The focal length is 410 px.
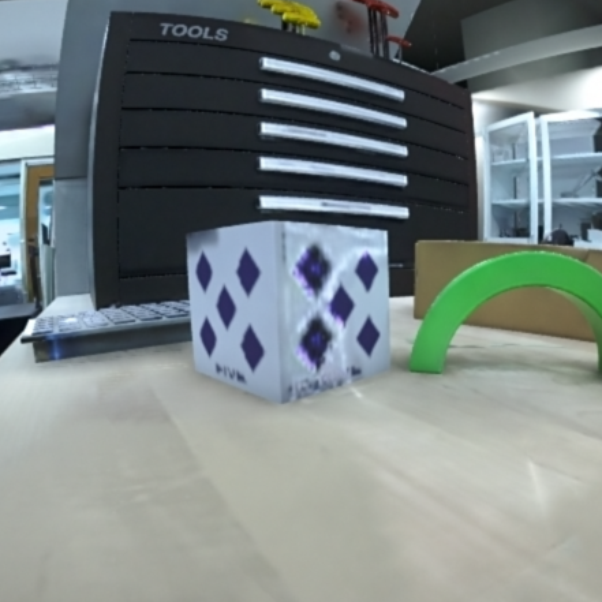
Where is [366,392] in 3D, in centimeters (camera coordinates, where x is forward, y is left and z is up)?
(18.5, -3.1, -4.2)

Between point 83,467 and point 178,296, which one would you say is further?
point 178,296

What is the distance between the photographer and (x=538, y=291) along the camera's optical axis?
324mm

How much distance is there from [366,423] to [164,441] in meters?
0.075

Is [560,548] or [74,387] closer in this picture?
[560,548]

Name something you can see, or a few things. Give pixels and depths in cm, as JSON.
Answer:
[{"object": "white box", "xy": [251, 310], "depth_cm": 18.0}, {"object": "green arch", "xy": [426, 351], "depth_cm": 21.2}]

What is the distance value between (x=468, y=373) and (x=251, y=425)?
0.130 meters

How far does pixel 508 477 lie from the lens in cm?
10.2

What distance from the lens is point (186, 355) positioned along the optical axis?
26.2cm

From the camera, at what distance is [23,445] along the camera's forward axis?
0.121 metres

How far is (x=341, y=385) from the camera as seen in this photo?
195 mm

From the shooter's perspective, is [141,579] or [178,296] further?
[178,296]

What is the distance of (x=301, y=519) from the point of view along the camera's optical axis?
8.9 cm

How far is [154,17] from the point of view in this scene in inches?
17.46

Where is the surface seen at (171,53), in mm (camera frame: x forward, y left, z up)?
(461, 172, 335)

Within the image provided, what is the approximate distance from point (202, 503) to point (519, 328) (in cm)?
33.4

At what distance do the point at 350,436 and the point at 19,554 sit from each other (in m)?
0.111

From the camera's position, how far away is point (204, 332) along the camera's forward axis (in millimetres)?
214
